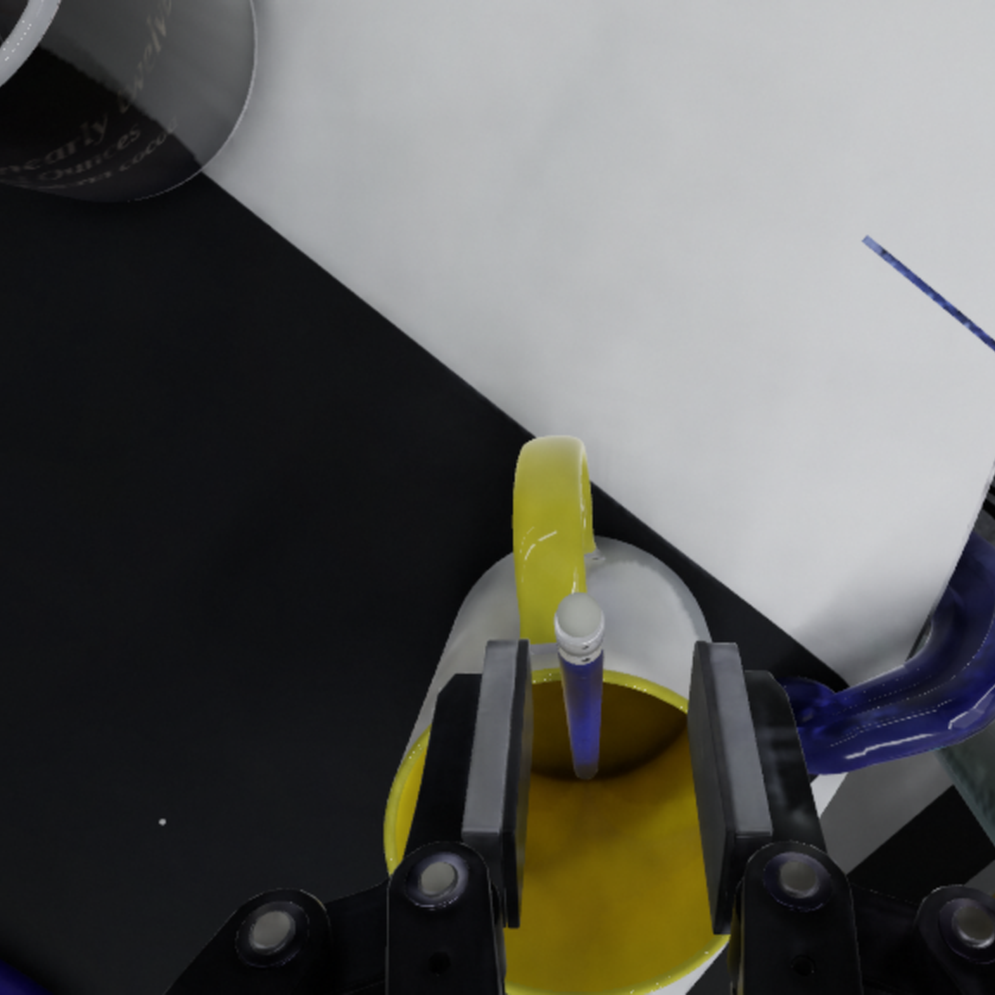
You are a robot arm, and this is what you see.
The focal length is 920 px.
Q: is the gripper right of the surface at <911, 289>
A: nope
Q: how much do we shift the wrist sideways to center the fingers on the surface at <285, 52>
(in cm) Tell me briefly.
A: Best guess: 8.5 cm left.
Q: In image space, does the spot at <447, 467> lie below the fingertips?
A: Nope.
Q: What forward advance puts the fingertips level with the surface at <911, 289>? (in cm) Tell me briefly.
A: Around 14.2 cm forward.
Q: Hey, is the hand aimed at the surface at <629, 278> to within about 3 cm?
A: yep
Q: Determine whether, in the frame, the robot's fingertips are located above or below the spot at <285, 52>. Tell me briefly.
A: The robot's fingertips appear below the spot at <285, 52> in the frame.
